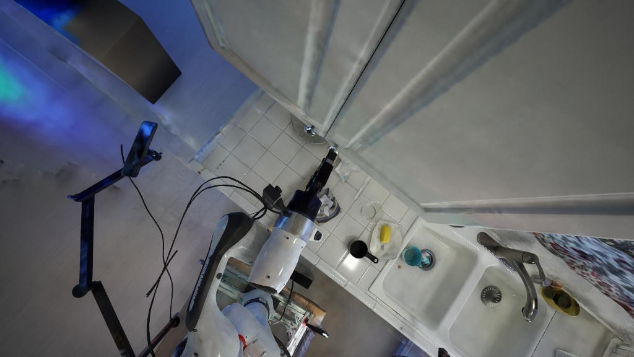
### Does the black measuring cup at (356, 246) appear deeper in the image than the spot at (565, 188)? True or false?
true

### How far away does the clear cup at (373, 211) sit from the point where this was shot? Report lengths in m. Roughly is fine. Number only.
1.22

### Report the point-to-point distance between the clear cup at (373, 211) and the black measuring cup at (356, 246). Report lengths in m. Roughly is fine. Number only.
0.17

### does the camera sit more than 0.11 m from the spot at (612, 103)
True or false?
true

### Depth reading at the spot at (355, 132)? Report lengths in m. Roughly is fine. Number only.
0.56

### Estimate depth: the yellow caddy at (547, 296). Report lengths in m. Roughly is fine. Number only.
1.25

